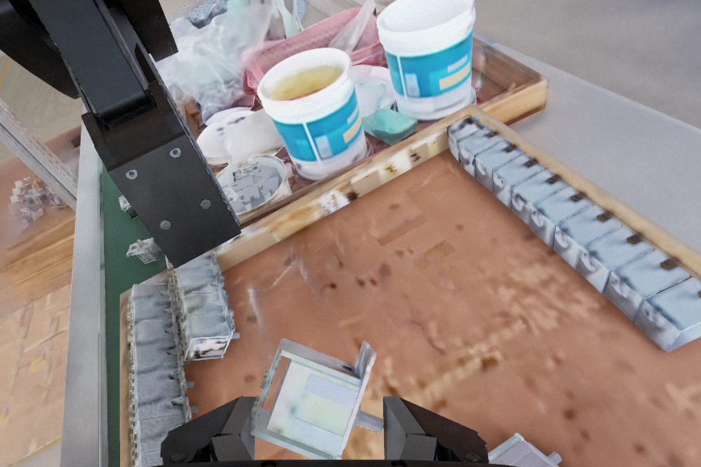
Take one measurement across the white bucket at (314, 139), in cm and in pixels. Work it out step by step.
Physical span ≈ 11.0 cm
Opposite edges: (277, 131), (356, 95)
Span in the image = √((356 - 277)² + (131 - 95)²) = 87 px
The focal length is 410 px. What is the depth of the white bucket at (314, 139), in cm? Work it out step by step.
Depth = focal length · physical span / span in the image = 410 · 11.0 / 87 = 51.8 cm
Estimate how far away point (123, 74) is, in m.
0.126
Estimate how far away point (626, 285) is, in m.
0.251
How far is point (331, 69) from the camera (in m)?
0.547
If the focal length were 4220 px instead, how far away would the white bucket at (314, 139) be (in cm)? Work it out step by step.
Depth = focal length · physical span / span in the image = 4220 · 11.0 / 87 = 533.6 cm
